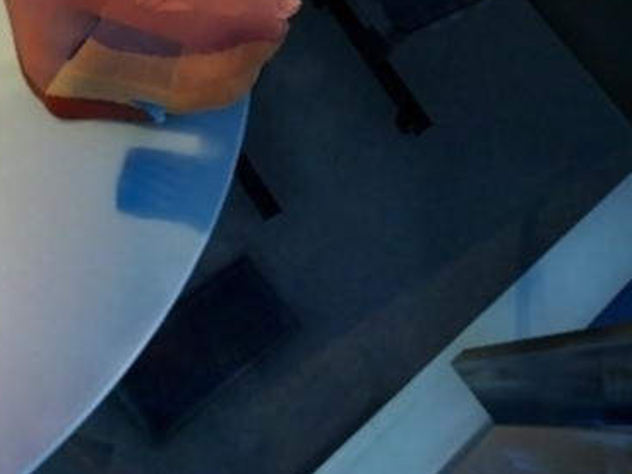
What's the camera depth reading for pixel (374, 452)? Use meters. Answer: 1.52
Which of these is closer to the viewer: pixel (417, 377) or pixel (408, 50)? Answer: pixel (417, 377)
What distance separates pixel (96, 154) from the camera? Use meters. Answer: 0.44
Give an estimate of the distance between pixel (417, 377) and pixel (406, 214). Use meters. Answer: 0.44
Tell me the distance between pixel (257, 319) and pixel (408, 50). Use meters. Answer: 0.95
Range to pixel (295, 218)? Use meters. Answer: 1.63
